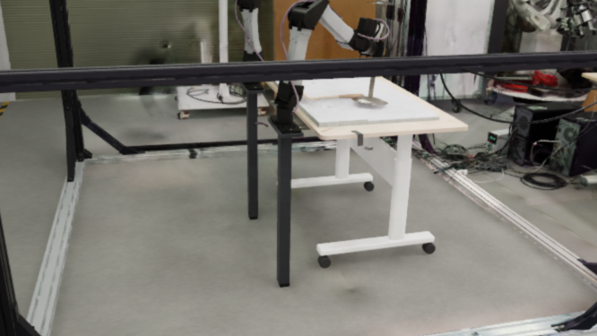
How far into the scene is the surface at (233, 135), counting from the camera, in metres? Number only.

4.14

The surface at (93, 198) is it farther from camera than the silver metal utensil stand at (376, 100)? Answer yes or no.

Yes

Distance from camera to the surface at (246, 257): does it exceed 4 m? Answer yes or no.

No

what depth is the surface at (567, 174) at
(Unit: metres) Number only.

3.50

Quick one: depth of the surface at (139, 193), in metres? Number only.

3.21

